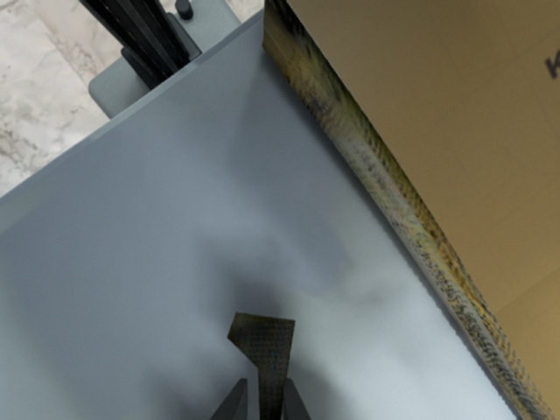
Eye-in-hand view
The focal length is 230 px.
Looking through the camera, pixel (429, 327) is about 5.6 inches away.
The range from the camera to the dark scrap at pixel (268, 350) is 3.6 inches.
Of pixel (433, 314) and pixel (42, 28), the shallower in depth is pixel (433, 314).
From the viewpoint of this photo, pixel (91, 400) is 5.3 inches away.
